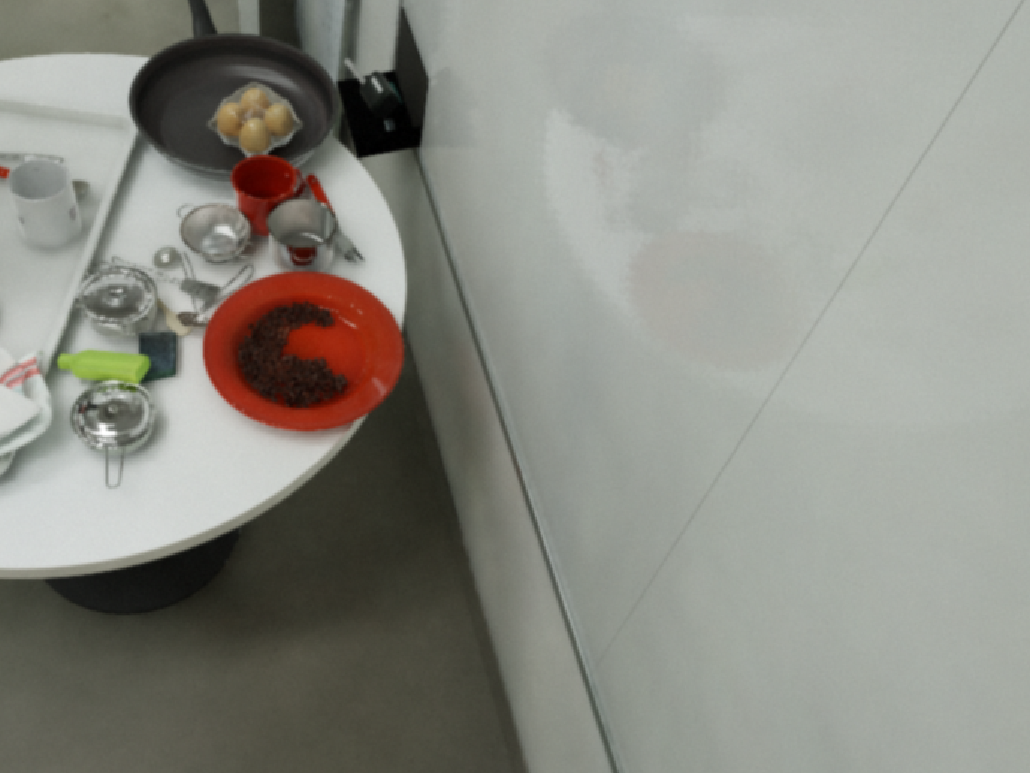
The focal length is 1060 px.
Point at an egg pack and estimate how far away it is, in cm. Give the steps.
Pixel: (269, 121)
Opposite edges: (230, 96), (278, 145)
Size in the image = sqrt((278 - 230)^2 + (145 - 96)^2) = 69 px
Physical size ≈ 9.9 cm
Distance from the camera = focal length * physical size / size in the image = 1060 * 9.9 / 69 = 152.1 cm
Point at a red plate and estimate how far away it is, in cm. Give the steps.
Pixel: (365, 328)
Opposite edges: (203, 350), (403, 350)
Size in the image = 403 - 203 = 200 px
Physical size ≈ 25.9 cm
Distance from the camera = focal length * physical size / size in the image = 1060 * 25.9 / 200 = 137.3 cm
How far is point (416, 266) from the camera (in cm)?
206.7
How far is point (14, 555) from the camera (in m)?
1.200
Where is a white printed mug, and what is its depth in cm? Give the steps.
Pixel: (39, 178)
Opposite edges: (32, 155), (55, 249)
Size in the image = sqrt((55 - 32)^2 + (249 - 155)^2) = 97 px
Physical size ≈ 12.8 cm
Distance from the camera = focal length * physical size / size in the image = 1060 * 12.8 / 97 = 139.9 cm
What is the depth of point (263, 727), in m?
1.835
